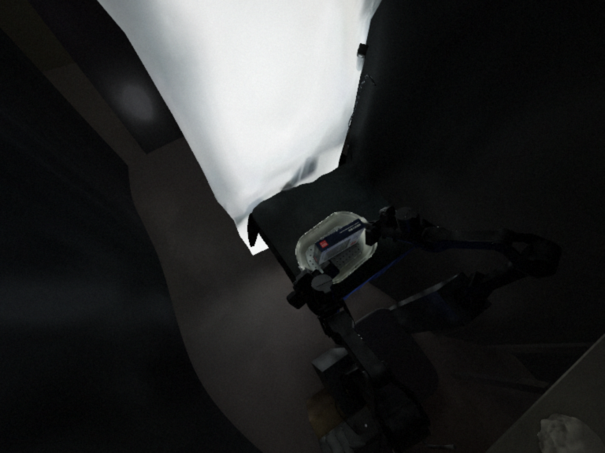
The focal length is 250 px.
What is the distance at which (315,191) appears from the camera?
1.098 m

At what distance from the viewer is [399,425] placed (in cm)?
42.5

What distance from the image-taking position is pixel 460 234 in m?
0.695

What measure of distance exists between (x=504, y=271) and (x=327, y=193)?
2.169 feet

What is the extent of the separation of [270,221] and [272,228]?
0.113 feet

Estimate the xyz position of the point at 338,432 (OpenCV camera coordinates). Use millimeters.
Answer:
(131, 753, 909)

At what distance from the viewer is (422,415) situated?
1.438 ft

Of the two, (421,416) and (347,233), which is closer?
(421,416)

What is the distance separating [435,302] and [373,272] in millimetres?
271

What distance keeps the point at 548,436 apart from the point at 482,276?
492 mm

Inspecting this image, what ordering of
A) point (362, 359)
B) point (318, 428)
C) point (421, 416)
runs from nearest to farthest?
1. point (421, 416)
2. point (362, 359)
3. point (318, 428)

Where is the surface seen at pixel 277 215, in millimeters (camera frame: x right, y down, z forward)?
(-103, -48, 1041)

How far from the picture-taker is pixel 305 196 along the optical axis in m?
1.086

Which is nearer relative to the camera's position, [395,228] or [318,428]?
[395,228]

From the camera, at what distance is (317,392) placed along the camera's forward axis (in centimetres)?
139.1

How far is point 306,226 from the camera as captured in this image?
1.019 metres

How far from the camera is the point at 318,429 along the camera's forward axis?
3.179 feet
